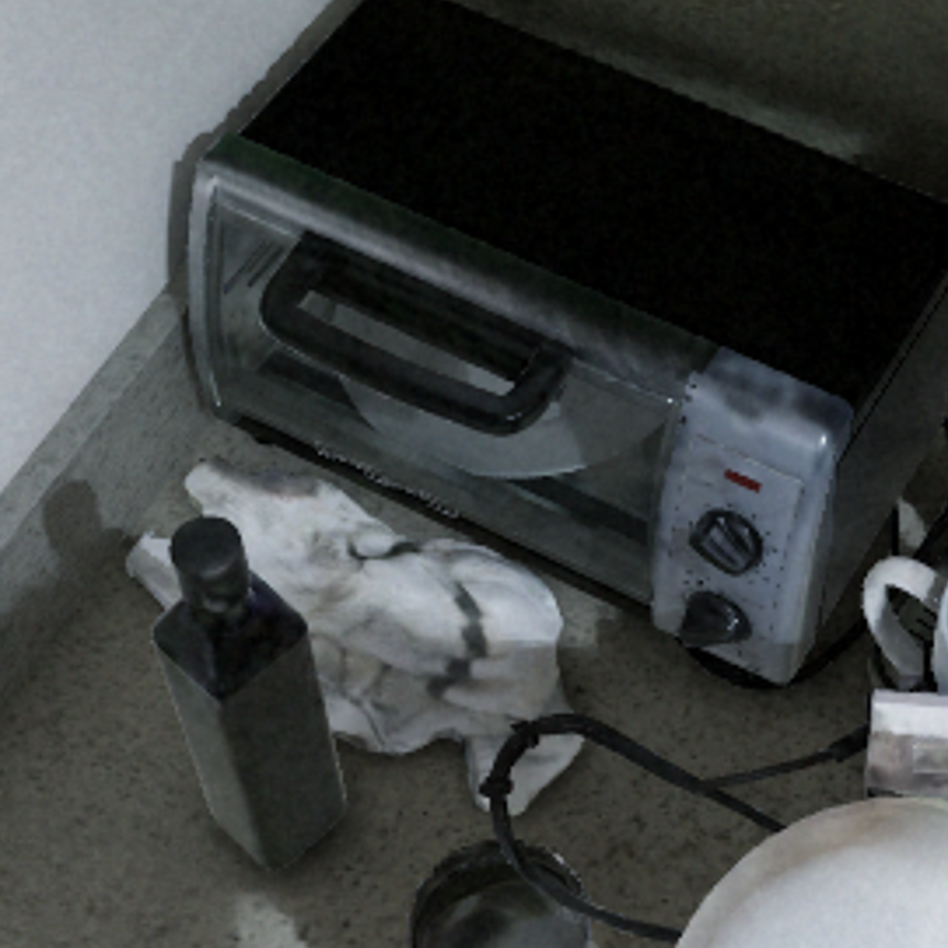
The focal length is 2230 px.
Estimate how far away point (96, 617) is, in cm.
125.6
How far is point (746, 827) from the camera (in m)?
1.196
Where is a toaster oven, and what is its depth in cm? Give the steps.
Pixel: (568, 330)
Edges: (210, 150), (916, 467)
Size in pixels = √((916 - 210)² + (467 - 150)²) = 774 px
Physical size ≈ 41.8 cm
Depth = focal length × physical size / size in pixels = 2230 × 41.8 / 774 = 120.4 cm
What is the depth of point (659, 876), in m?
1.177
